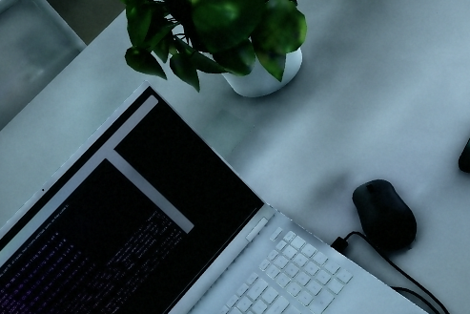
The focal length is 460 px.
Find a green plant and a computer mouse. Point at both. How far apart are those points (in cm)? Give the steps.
Green plant: at (239, 45), depth ≈ 60.4 cm
Computer mouse: at (390, 223), depth ≈ 52.6 cm
Offset in the image plane ≈ 27.8 cm
Depth offset = 60.4 − 52.6 = 7.8 cm
Distance = √(offset in the image plane² + depth offset²) = √(27.8² + 7.8²) = 28.9 cm
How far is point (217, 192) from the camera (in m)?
0.590
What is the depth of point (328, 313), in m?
0.516
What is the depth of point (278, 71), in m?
0.670
